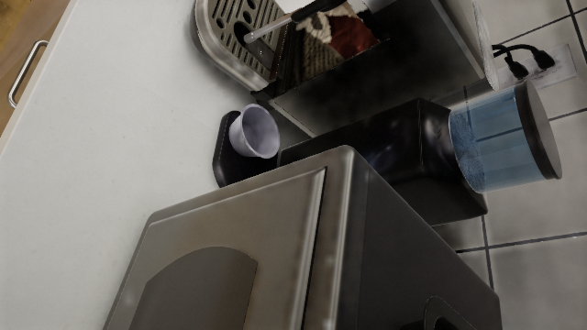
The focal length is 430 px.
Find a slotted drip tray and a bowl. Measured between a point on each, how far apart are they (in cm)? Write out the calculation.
Slotted drip tray: at (251, 14), depth ≈ 64.3 cm
Bowl: at (245, 133), depth ≈ 60.5 cm
Difference in the image plane ≈ 17.9 cm
Depth difference = 64.3 - 60.5 = 3.8 cm
Distance = √(difference in the image plane² + depth difference²) = √(17.9² + 3.8²) = 18.3 cm
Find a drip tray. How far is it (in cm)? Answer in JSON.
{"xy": [204, 46], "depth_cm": 57.3}
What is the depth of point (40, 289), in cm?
37.3
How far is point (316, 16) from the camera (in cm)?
68.8
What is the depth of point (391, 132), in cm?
54.4
